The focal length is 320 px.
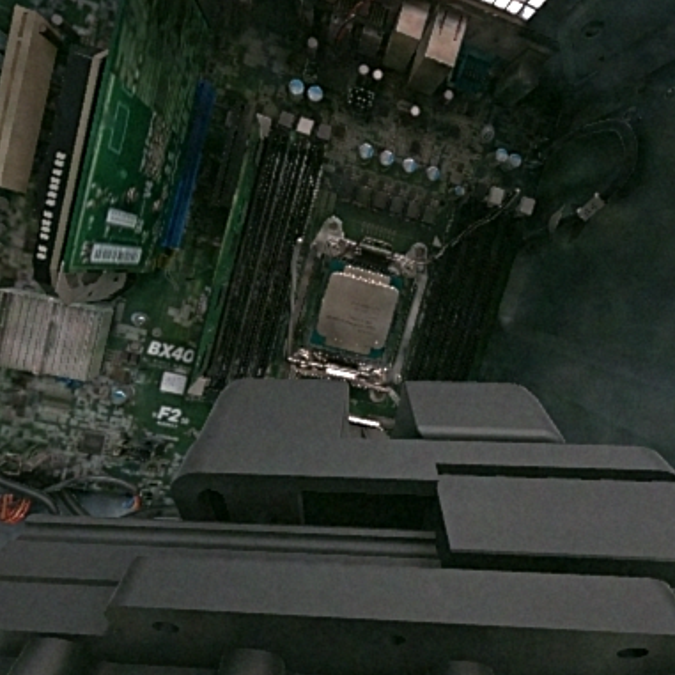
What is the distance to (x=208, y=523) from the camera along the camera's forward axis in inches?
1.65

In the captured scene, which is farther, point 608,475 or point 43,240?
point 43,240

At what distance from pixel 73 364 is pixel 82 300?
70mm

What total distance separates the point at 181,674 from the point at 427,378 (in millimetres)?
181

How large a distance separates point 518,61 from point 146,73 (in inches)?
7.31

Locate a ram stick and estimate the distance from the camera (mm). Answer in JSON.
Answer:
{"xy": [257, 144], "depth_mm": 147}

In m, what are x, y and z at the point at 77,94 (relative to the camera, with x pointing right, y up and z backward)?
(-0.089, 0.084, -0.098)

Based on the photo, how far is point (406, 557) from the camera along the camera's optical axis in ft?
0.130

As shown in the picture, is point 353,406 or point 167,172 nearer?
point 167,172

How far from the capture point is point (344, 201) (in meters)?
0.179

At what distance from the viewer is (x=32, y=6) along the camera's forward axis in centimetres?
14.0

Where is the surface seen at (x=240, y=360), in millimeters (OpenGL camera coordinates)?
(-57, -9, -190)

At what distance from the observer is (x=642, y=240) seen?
12.9cm

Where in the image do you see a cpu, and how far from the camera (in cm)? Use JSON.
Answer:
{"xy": [349, 303], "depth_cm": 18.7}

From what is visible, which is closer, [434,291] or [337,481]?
[337,481]

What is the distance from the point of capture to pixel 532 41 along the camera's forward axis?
0.458 feet

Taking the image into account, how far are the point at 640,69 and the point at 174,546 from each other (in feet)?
0.796

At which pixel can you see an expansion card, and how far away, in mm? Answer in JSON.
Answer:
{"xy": [101, 209], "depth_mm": 115}

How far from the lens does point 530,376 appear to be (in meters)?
0.173

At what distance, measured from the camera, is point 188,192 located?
0.166 meters
